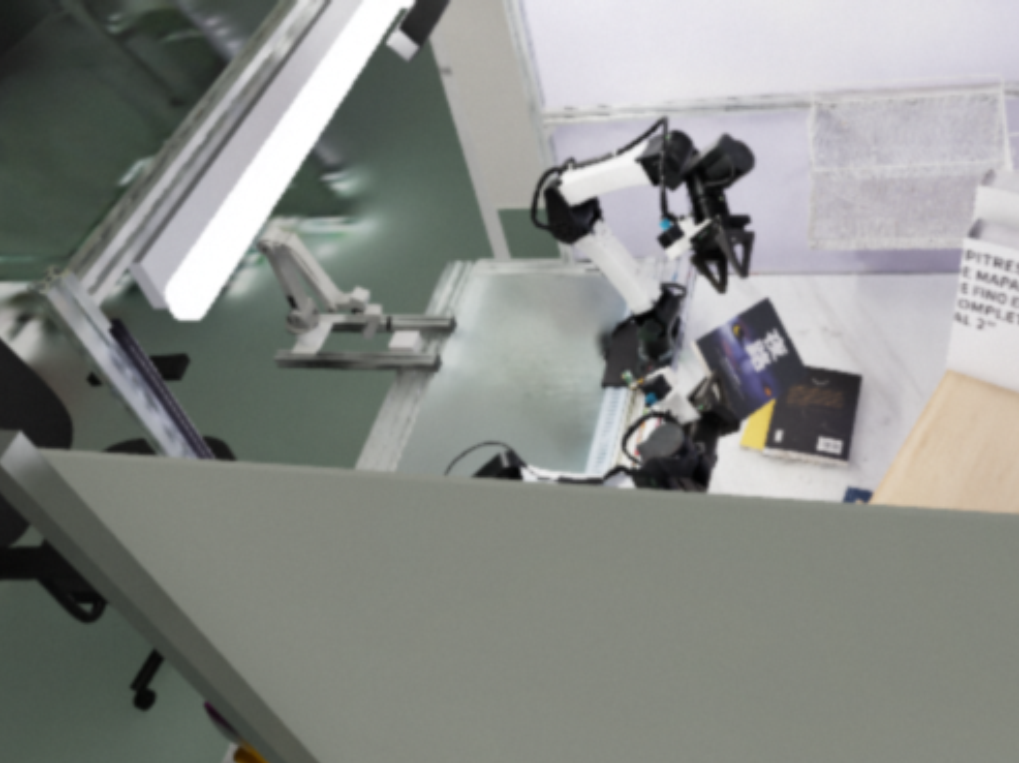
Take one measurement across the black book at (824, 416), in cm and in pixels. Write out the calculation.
True size ≈ 14.4 cm
Opposite edges: (773, 408), (855, 422)
Size in pixels = √((855 − 773)² + (422 − 408)²) = 83 px
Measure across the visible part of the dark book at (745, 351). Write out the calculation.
True size ≈ 14.6 cm
Opposite edges: (727, 320), (774, 399)
Size in pixels = √((774 − 727)² + (399 − 320)²) = 92 px
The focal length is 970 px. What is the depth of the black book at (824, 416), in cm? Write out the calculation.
Depth = focal length × true size / size in pixels = 970 × 14.4 / 83 = 168.3 cm
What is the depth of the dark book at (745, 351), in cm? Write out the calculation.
Depth = focal length × true size / size in pixels = 970 × 14.6 / 92 = 153.9 cm
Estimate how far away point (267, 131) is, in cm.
108.0
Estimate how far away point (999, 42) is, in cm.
164.2
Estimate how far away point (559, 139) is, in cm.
202.6
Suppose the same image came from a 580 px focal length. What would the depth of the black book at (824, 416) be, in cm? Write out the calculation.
Depth = focal length × true size / size in pixels = 580 × 14.4 / 83 = 100.6 cm
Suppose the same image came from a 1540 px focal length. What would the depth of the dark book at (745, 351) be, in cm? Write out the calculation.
Depth = focal length × true size / size in pixels = 1540 × 14.6 / 92 = 244.4 cm
